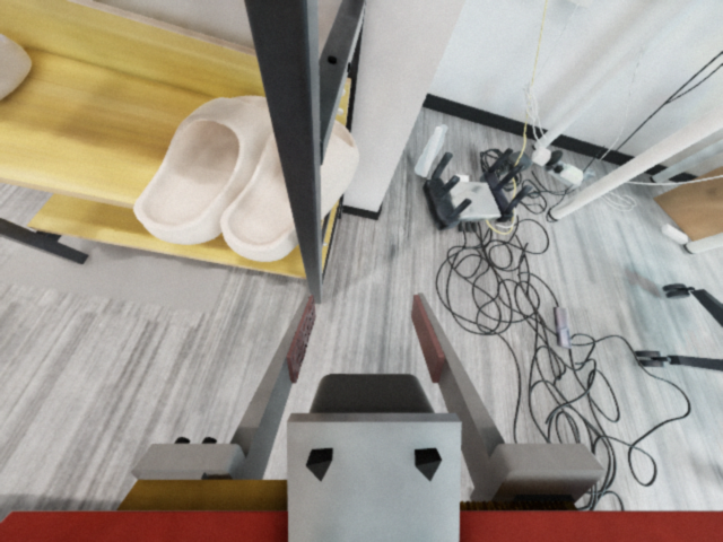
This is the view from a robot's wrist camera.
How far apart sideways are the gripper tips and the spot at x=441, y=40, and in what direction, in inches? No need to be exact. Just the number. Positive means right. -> 4
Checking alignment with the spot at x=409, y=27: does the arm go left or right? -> right
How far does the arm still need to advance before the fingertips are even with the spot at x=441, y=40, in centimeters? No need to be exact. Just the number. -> 30
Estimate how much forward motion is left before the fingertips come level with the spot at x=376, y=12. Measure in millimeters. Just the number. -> 297
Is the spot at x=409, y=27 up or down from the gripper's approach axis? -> up
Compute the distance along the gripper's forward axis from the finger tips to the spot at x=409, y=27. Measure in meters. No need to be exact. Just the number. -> 0.30
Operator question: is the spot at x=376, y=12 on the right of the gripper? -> Yes.
